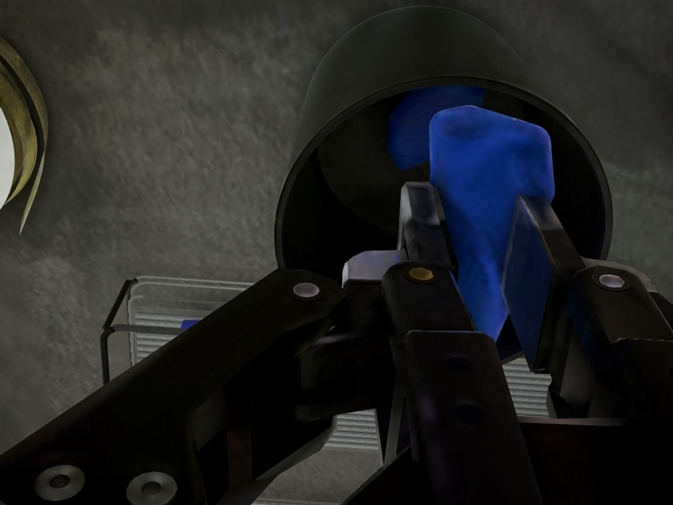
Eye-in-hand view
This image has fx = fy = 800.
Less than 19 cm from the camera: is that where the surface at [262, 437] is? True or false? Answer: true
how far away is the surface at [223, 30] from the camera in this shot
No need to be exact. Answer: It's 28 cm away.
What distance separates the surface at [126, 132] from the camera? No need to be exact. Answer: Its depth is about 29 cm.
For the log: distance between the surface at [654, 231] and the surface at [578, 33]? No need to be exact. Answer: Roughly 9 cm.
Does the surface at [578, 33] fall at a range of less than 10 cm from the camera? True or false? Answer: false
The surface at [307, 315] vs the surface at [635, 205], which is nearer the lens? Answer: The surface at [307, 315], by the look of it.
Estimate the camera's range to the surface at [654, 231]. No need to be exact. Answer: It's roughly 31 cm from the lens.
